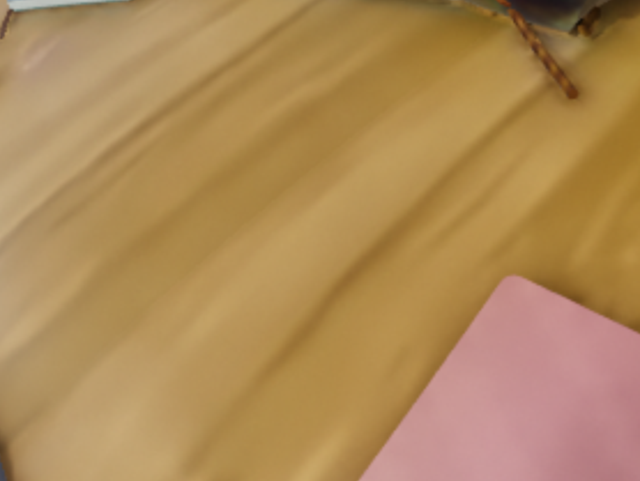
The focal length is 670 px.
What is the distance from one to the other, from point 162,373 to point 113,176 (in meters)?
0.14

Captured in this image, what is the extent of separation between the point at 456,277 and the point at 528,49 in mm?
172

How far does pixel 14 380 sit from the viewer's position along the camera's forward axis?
11.97 inches

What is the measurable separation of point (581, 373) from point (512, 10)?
9.51 inches

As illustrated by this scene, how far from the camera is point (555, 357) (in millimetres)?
236

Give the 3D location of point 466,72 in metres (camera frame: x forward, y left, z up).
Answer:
(0.376, -0.083, 0.098)

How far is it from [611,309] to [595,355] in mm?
38

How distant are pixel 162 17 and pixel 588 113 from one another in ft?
1.06

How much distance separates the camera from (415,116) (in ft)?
1.18

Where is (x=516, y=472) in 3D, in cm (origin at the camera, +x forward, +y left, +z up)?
(21.5, -6.5, -8.1)

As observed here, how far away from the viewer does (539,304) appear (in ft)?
0.82

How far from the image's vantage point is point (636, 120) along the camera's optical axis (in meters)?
0.33

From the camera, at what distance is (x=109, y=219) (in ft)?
1.18

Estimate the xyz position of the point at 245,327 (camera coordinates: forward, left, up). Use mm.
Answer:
(296, 33, -38)

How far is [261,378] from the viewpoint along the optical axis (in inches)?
10.96

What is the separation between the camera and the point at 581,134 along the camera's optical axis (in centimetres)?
32.8

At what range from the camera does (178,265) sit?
12.87 inches

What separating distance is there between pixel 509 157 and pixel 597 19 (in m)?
0.13
